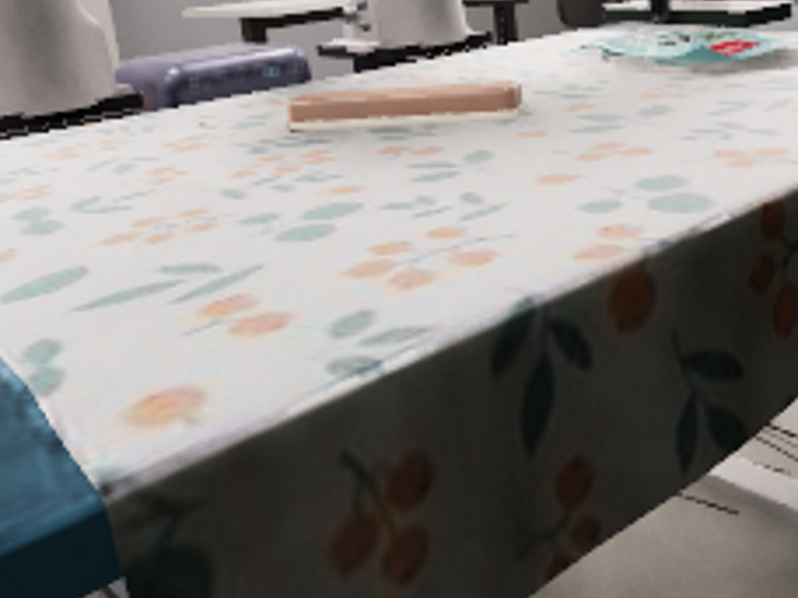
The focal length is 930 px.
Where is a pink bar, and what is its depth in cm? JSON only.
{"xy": [365, 103], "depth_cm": 73.4}
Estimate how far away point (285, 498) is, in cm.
28.3
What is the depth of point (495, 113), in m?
0.708
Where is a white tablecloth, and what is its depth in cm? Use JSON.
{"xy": [306, 561], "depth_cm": 28.7}
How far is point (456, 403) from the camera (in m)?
0.327
